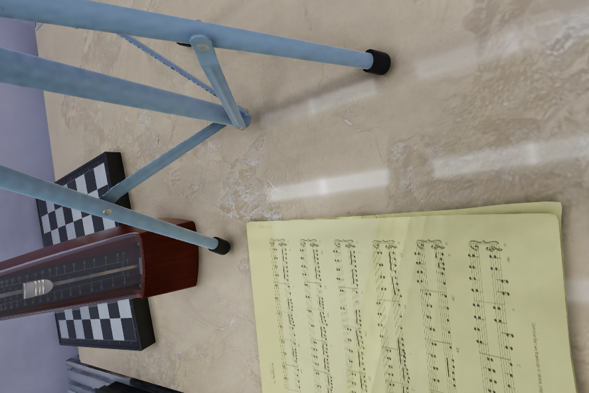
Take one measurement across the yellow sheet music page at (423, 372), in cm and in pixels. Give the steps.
True span ~ 30.1 cm
Edges: (261, 378), (572, 368)
Span in pixels = sqrt((572 - 261)**2 + (378 - 368)**2) = 311 px
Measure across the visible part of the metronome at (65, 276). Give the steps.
True span ~ 6.1 cm
Edges: (60, 252), (73, 310)
Span in pixels = sqrt((73 - 60)**2 + (310 - 252)**2) = 59 px
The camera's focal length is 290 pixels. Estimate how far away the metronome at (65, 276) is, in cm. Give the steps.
Depth = focal length * true span / span in pixels = 290 * 6.1 / 59 = 30.0 cm
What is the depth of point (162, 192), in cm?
42.5
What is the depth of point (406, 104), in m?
0.251
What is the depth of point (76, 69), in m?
0.180
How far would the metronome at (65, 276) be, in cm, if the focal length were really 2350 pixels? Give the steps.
Depth = focal length * true span / span in pixels = 2350 * 6.1 / 59 = 243.0 cm
